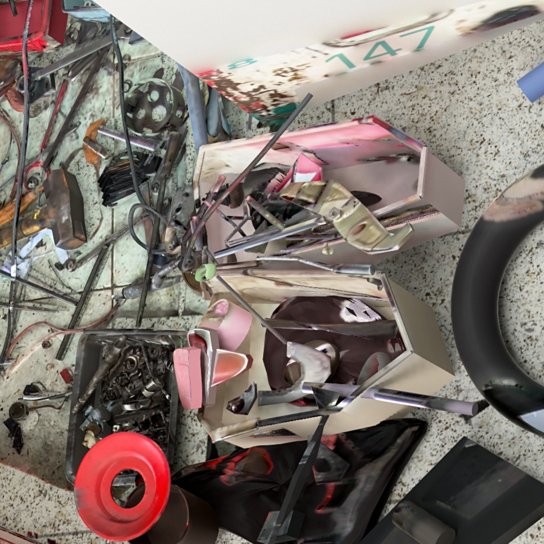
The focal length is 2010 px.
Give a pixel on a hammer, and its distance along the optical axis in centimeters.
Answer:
(70, 208), 331.5 centimeters

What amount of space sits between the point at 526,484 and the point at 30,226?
1001 millimetres

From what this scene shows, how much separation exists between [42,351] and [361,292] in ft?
2.03

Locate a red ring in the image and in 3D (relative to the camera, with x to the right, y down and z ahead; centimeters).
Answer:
(97, 497), at (-25.9, 33.6, 299.0)

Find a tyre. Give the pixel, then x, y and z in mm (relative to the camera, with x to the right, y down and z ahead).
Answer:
(517,220), at (358, -75, 2926)

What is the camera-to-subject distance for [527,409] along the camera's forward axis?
2.83m

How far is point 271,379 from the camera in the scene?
10.021ft

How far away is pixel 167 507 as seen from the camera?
119.07 inches

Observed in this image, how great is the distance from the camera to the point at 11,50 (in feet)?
11.41

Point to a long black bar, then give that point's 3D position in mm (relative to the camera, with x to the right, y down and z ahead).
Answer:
(310, 459), at (56, 271, 2895)

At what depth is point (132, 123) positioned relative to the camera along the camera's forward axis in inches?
131.76

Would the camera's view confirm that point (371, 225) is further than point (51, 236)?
No

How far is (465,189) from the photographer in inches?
120.04

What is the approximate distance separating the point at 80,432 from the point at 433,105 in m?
0.76

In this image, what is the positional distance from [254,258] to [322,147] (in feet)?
0.75

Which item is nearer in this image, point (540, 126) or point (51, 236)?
point (540, 126)

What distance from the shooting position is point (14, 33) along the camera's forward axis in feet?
11.54

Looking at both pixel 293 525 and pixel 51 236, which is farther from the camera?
pixel 51 236

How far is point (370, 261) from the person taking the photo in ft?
10.09

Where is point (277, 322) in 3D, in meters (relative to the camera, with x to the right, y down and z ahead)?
(0.008, 0.075, 2.986)

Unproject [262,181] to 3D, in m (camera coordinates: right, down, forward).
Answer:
(-0.015, -0.142, 3.142)
